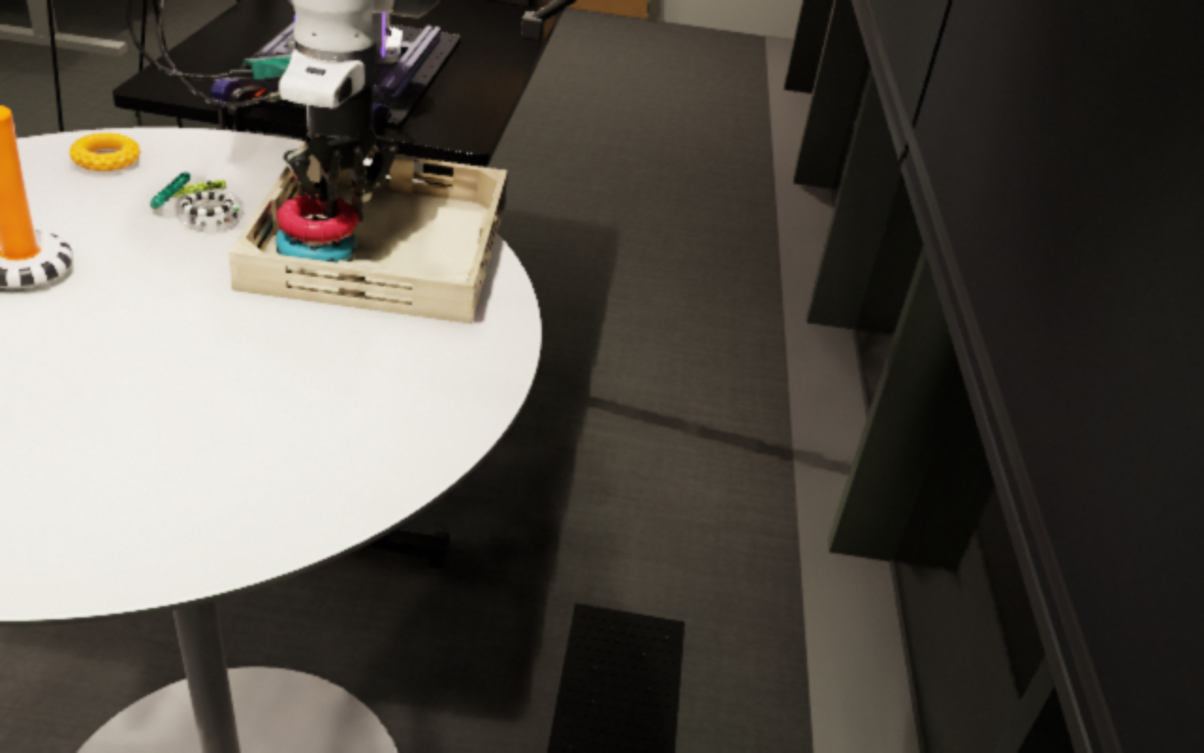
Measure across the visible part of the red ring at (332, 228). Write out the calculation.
Physical size: about 9.4 cm
Opposite edges: (276, 218), (357, 222)
Size in pixels = sqrt((357 - 276)^2 + (222 - 218)^2) = 81 px
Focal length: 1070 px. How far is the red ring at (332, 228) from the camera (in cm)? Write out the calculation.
Depth = focal length * physical size / size in pixels = 1070 * 9.4 / 81 = 124.2 cm
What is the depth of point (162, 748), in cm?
190.9
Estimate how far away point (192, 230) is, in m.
1.342
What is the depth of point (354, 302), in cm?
124.7
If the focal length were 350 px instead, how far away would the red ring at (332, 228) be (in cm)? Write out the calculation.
Depth = focal length * physical size / size in pixels = 350 * 9.4 / 81 = 40.6 cm
